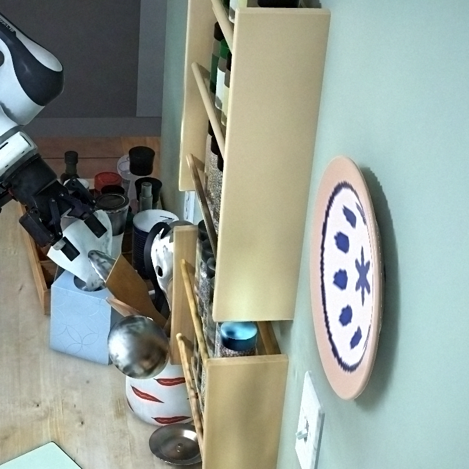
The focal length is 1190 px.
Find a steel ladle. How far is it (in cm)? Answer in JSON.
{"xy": [134, 335], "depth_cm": 170.9}
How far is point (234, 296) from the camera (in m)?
1.334
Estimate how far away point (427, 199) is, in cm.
90.8
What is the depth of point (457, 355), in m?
0.853
